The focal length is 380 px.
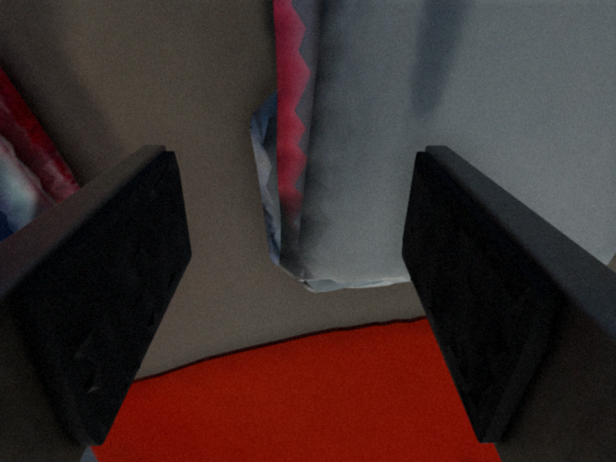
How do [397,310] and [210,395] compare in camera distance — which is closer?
[397,310]

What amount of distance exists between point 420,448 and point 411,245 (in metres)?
0.20

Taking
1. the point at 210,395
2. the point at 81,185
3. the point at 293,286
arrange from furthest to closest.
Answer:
the point at 210,395
the point at 293,286
the point at 81,185

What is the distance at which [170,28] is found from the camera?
0.395ft

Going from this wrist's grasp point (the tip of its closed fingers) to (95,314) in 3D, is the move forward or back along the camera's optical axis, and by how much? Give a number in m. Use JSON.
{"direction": "back", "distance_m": 0.034}

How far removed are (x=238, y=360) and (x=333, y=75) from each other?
14.7 cm

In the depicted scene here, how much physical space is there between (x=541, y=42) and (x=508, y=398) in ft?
0.26

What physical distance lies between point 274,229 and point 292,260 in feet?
0.04

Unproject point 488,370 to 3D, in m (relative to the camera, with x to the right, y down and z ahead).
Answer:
(0.021, 0.016, 0.044)

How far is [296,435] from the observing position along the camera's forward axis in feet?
0.70

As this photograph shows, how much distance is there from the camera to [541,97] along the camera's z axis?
92mm

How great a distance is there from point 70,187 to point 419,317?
15.3 cm

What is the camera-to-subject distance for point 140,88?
129 mm

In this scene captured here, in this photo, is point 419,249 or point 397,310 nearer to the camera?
point 419,249

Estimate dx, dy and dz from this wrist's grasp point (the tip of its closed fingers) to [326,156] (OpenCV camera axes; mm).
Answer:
(7, -13, 11)

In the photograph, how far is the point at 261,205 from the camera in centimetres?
15.0

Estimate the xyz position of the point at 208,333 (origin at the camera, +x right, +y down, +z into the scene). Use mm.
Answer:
(-48, 49, 183)

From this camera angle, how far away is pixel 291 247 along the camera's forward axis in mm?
108

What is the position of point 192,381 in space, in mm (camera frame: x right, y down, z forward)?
(-58, 75, 192)

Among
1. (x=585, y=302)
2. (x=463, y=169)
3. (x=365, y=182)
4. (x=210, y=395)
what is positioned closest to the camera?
(x=585, y=302)

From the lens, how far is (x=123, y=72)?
4.98 inches

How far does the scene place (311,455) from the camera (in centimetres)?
22.4

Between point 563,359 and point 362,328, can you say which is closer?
point 563,359

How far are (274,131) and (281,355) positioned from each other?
115 millimetres

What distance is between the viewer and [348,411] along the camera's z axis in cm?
20.4

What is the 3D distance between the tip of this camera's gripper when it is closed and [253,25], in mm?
74

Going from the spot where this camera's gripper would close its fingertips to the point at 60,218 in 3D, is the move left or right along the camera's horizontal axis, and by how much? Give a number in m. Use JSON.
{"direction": "left", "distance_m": 0.027}
